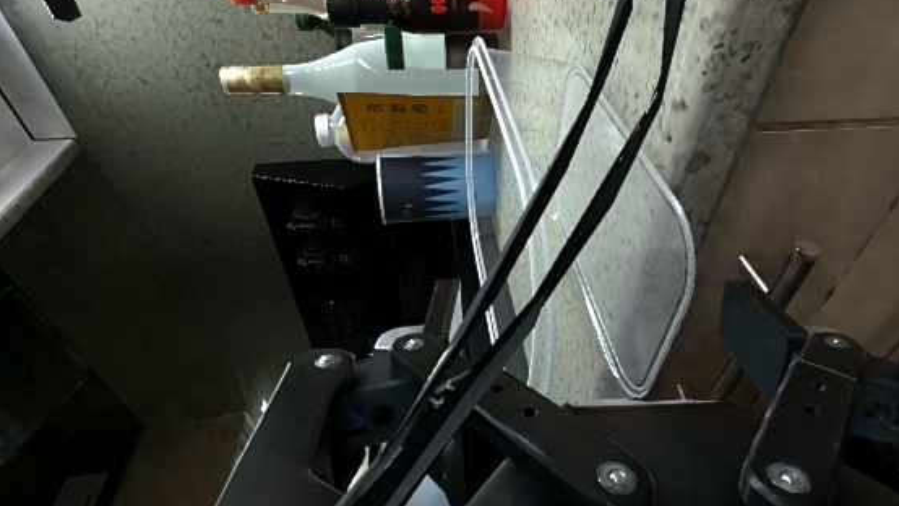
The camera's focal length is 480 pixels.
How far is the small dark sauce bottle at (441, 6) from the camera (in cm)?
41.7
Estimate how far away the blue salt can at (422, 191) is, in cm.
57.9
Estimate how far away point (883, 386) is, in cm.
10.8
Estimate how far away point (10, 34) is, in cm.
61.0
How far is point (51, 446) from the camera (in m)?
1.070
